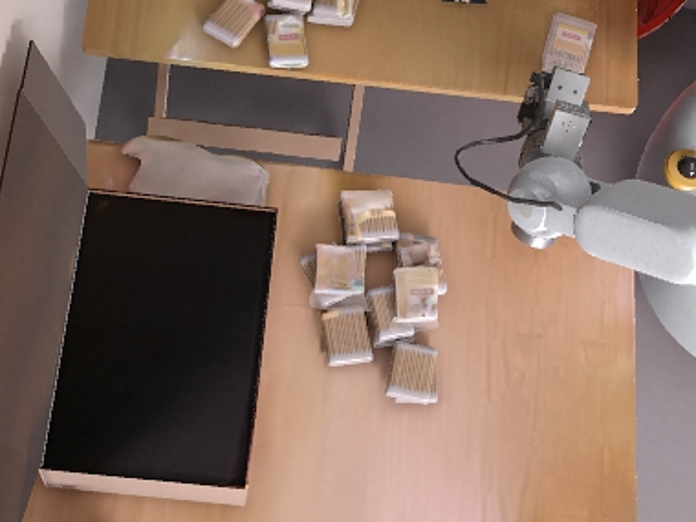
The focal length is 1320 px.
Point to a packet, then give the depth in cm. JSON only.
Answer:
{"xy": [290, 30], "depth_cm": 178.5}

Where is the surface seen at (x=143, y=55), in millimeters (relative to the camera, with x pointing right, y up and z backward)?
(-274, 276, -1765)

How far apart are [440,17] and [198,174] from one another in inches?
16.43

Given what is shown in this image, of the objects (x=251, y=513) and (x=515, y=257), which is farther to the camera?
(x=515, y=257)

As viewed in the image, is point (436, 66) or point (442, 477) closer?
point (442, 477)

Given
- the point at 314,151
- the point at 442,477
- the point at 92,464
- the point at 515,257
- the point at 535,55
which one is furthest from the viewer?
the point at 314,151

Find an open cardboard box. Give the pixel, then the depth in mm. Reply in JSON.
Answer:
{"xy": [143, 301], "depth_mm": 1546}

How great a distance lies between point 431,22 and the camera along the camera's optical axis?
1834 millimetres

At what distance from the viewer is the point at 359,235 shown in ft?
5.473

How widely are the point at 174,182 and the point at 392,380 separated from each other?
38.2 cm

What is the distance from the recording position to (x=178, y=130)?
2.229 metres

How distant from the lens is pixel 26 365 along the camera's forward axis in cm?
140.4

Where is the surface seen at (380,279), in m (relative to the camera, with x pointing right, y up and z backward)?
(0.041, -0.023, -1.683)

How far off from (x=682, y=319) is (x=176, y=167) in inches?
35.02

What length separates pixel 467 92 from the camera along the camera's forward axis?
180.4 cm

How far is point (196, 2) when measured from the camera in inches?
71.00

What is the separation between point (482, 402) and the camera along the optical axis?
5.371ft

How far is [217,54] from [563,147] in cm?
49.2

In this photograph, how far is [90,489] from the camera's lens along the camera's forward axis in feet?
5.021
